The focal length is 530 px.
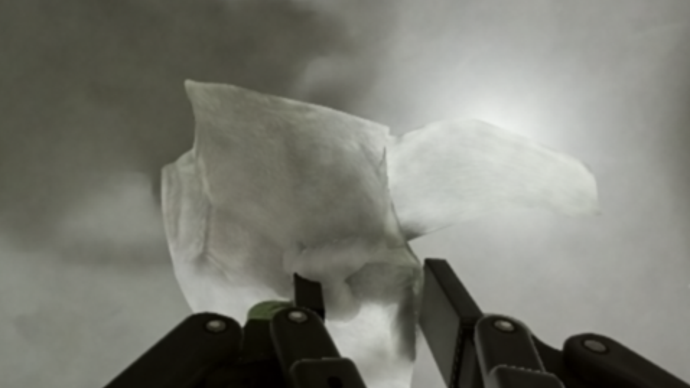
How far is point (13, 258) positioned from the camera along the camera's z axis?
0.907ft

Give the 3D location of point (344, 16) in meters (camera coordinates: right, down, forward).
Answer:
(-0.001, -0.085, 0.246)

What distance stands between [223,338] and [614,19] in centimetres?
23.4

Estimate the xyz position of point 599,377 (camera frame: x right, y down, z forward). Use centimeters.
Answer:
(5.3, 3.8, 11.9)

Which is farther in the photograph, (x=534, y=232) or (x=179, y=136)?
(x=534, y=232)

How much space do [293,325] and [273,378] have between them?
1.2 cm

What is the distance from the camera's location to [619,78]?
0.260 m

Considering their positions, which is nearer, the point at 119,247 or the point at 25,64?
the point at 25,64

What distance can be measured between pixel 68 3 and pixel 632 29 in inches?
10.55

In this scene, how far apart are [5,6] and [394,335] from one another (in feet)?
0.770

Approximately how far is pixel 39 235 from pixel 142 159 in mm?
73

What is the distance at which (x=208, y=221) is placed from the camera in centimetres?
18.6

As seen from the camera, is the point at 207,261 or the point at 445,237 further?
the point at 445,237

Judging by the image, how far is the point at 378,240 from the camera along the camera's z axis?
0.485ft

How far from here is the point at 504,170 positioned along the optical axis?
12.4 centimetres

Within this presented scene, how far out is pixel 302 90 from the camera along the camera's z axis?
0.255 m

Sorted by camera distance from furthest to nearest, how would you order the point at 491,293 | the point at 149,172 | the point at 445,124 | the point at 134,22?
1. the point at 491,293
2. the point at 149,172
3. the point at 134,22
4. the point at 445,124

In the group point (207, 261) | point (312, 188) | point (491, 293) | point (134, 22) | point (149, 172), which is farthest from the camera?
point (491, 293)

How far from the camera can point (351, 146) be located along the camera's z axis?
12.2 cm

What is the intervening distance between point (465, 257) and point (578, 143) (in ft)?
0.260

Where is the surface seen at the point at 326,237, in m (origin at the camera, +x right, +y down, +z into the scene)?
(-0.006, 0.012, 0.153)

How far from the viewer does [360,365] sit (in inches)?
7.17

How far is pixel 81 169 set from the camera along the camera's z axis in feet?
0.863
